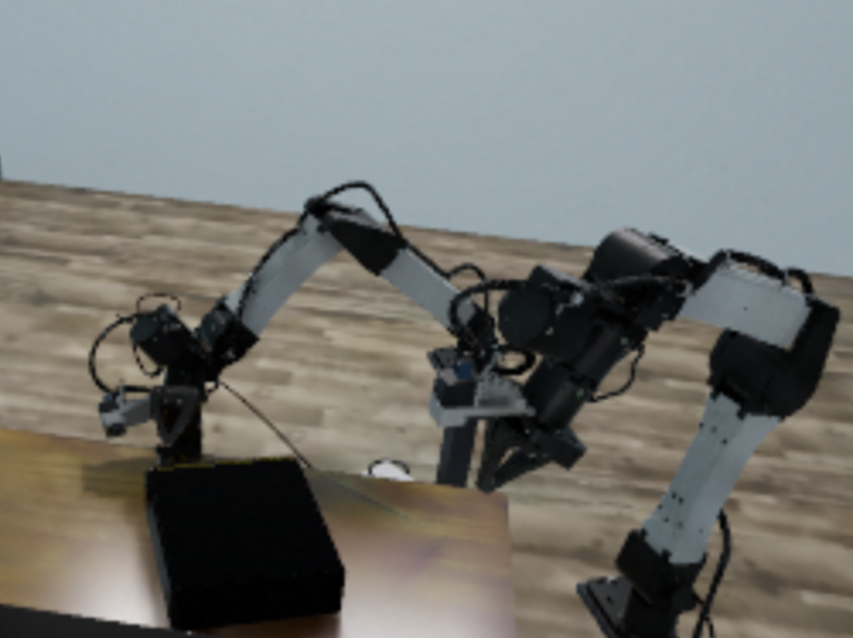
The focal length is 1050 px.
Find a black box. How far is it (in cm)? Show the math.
Location: (203, 547)
Opposite edges: (153, 551), (327, 529)
Size in pixels = √((327 − 153)² + (551 − 529)²) = 175 px
Actual size ≈ 21.8 cm
Distance = focal length × actual size ÷ size in pixels = 1050 × 21.8 ÷ 175 = 130.8 cm
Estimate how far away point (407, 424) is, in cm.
304.9
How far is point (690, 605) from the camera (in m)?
1.223
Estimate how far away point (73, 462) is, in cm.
152.1
